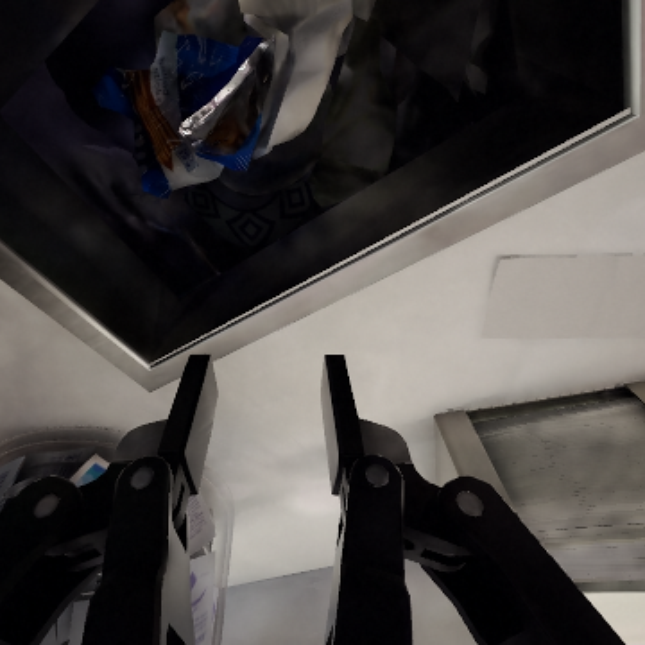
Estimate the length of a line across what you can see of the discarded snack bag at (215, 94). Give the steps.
True span ≈ 12.7 cm
Opposite edges: (134, 137), (273, 64)
Apparent span = sqrt((273 - 134)^2 + (137 - 64)^2) = 157 px
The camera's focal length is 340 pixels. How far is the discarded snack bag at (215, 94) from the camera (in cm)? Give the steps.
Distance from the camera = focal length * true span / apparent span = 340 * 12.7 / 157 = 27.5 cm
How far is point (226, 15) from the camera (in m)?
0.26
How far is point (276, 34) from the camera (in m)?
0.25
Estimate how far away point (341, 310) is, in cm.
18.8
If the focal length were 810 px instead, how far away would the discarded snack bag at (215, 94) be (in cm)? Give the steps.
Distance from the camera = focal length * true span / apparent span = 810 * 12.7 / 157 = 65.5 cm
